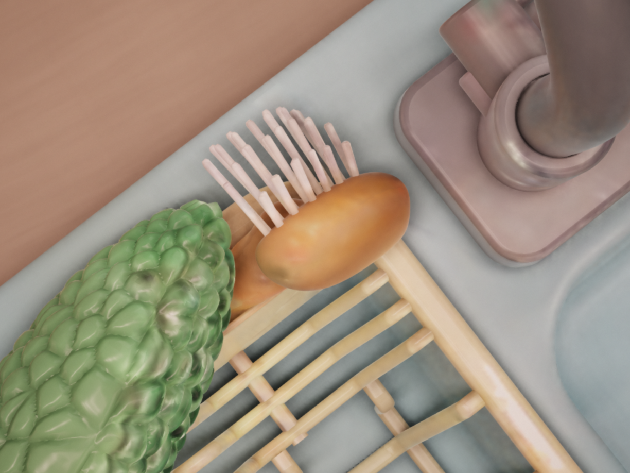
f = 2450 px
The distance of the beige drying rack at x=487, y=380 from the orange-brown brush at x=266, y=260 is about 7 cm.
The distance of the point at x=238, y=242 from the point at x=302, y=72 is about 4 cm.
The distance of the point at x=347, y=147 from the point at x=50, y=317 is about 8 cm.
